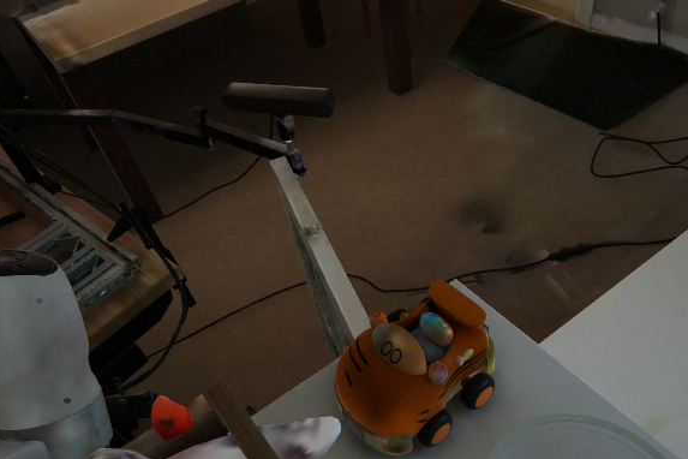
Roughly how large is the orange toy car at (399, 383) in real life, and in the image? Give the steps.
True size ≈ 12.4 cm
Opposite edges: (350, 427), (483, 310)
Apparent size = sqrt((483 - 350)^2 + (427 - 310)^2) = 177 px
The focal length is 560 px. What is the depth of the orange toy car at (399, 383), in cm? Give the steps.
Distance from the camera = focal length * true size / apparent size = 560 * 12.4 / 177 = 39.2 cm
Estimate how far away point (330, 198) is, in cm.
236.8
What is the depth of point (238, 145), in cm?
98.1
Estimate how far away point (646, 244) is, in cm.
191.9
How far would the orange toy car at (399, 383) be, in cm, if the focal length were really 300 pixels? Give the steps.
Distance from the camera = focal length * true size / apparent size = 300 * 12.4 / 177 = 21.0 cm
